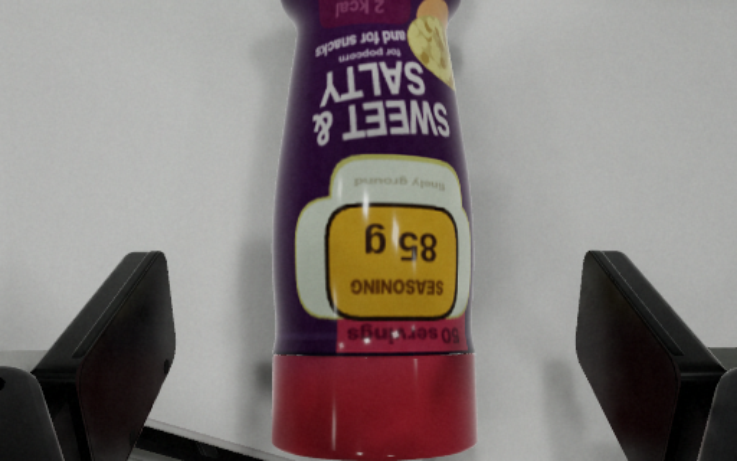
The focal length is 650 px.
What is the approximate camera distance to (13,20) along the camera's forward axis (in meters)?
0.200

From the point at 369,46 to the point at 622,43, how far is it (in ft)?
0.302

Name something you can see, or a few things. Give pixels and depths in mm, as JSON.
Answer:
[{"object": "container", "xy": [363, 232], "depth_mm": 138}]

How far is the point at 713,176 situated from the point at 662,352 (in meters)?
0.129

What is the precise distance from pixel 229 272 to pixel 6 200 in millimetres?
70

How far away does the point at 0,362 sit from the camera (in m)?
0.085

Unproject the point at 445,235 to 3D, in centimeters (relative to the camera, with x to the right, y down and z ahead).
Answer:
(1.7, 0.1, 14.3)

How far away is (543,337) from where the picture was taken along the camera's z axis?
0.184m

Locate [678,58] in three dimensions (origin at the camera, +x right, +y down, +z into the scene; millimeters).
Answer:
(94, -52, 196)

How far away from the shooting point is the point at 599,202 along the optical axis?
0.621 ft

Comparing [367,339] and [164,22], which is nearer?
[367,339]

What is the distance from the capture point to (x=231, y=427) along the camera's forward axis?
0.594ft

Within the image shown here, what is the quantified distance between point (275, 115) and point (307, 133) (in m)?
0.050

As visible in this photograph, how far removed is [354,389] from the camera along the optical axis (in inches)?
5.25

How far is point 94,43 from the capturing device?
19.8 cm

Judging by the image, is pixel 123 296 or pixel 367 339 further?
pixel 367 339

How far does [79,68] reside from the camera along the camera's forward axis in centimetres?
19.7
